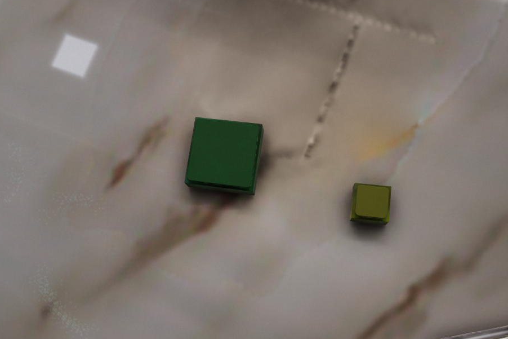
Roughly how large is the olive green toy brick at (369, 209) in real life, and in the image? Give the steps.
Real span: about 1.7 cm
Opposite edges: (368, 223), (372, 184)
Apparent span = sqrt((372 - 368)^2 + (223 - 184)^2) = 39 px
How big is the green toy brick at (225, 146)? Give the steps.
Real span: about 3.3 cm
Opposite edges: (219, 191), (229, 120)
Apparent span = sqrt((229 - 219)^2 + (191 - 120)^2) = 72 px
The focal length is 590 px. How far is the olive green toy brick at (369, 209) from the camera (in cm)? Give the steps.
Distance from the camera = focal length * real span / apparent span = 590 * 1.7 / 39 = 25.7 cm
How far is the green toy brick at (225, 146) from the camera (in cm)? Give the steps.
Distance from the camera = focal length * real span / apparent span = 590 * 3.3 / 72 = 27.0 cm
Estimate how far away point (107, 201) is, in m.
0.281
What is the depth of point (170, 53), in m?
0.294
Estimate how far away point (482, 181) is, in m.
0.259
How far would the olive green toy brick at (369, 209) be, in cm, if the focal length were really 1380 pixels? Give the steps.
Distance from the camera = focal length * real span / apparent span = 1380 * 1.7 / 39 = 60.2 cm
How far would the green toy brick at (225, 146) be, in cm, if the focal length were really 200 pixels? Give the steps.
Distance from the camera = focal length * real span / apparent span = 200 * 3.3 / 72 = 9.2 cm
